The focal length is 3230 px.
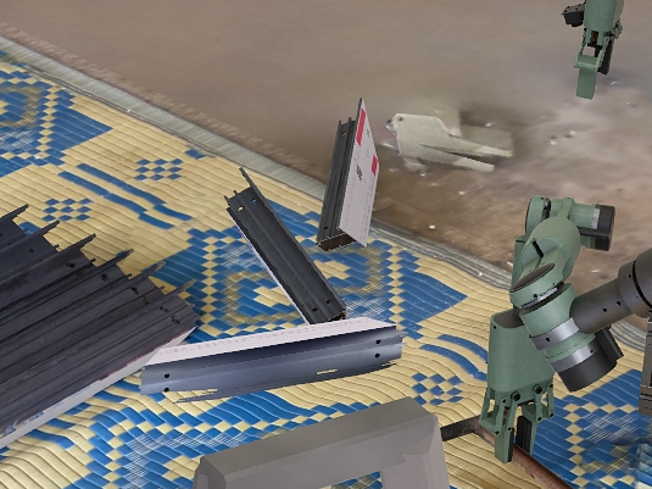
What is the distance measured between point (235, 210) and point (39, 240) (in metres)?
0.31

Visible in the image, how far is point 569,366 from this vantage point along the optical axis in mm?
3660

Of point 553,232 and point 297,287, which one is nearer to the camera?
point 553,232

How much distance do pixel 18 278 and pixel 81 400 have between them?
0.755ft

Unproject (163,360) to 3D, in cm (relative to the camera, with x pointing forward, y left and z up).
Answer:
(423.4, 21.3, -15.2)

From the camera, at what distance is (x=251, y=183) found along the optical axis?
463.5 centimetres

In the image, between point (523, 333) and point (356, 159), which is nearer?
point (523, 333)

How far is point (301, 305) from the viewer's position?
442.6 cm

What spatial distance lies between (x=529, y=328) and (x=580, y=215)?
1.022 feet

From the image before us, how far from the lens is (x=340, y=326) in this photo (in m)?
4.34

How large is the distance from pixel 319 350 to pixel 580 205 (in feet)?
1.68

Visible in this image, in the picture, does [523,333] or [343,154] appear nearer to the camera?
[523,333]

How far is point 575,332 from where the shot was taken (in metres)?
3.65

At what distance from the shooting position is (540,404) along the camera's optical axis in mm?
4102

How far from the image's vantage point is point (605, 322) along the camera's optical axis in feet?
11.93

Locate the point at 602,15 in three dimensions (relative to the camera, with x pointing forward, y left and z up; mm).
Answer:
(4369, -374, 310)

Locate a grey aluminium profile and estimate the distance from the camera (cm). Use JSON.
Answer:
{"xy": [241, 373], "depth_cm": 427.8}

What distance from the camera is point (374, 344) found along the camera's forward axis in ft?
14.24
